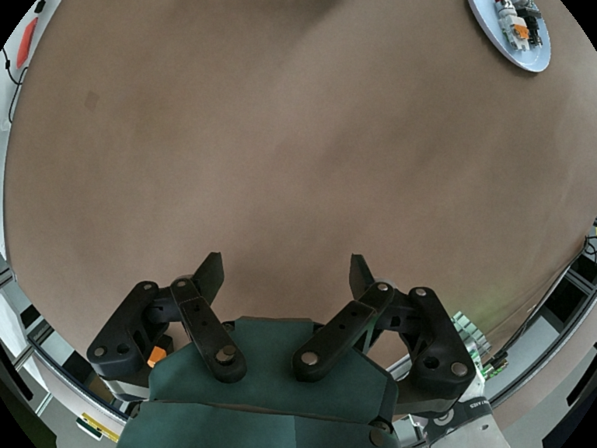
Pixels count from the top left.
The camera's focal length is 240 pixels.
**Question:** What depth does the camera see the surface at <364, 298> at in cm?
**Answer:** 9.7

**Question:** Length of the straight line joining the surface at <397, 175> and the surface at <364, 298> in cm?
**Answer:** 19.0

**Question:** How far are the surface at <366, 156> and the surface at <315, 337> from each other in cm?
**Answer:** 21.2

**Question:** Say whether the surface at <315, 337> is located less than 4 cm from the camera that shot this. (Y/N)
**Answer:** N.

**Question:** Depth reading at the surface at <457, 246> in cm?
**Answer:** 27.4

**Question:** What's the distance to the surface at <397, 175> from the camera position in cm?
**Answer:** 24.6

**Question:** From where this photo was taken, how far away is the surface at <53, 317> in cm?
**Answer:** 37.1

